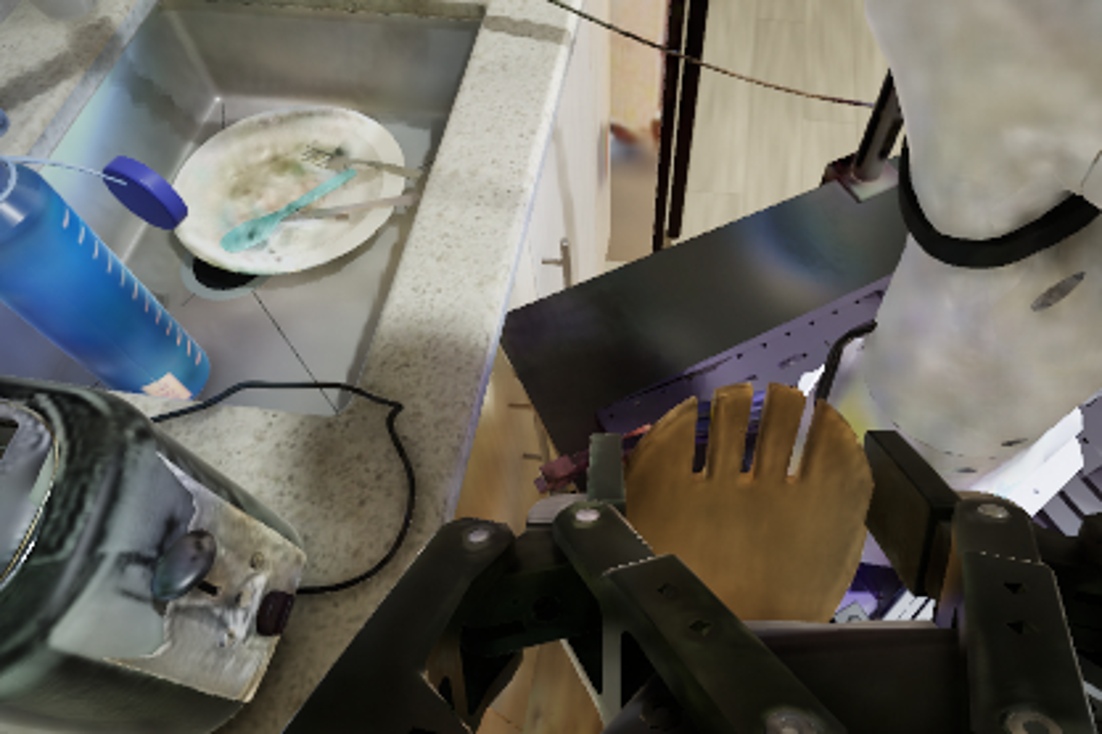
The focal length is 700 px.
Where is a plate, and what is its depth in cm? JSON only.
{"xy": [218, 196], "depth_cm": 83.6}
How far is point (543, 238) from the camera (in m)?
0.843
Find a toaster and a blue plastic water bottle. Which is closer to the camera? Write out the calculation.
Toaster: pixel (72, 616), depth ≈ 27.8 cm
Blue plastic water bottle: pixel (136, 336), depth ≈ 62.5 cm
Depths: 27.8 < 62.5
Answer: toaster
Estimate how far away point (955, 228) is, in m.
0.280
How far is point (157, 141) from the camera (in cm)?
84.0
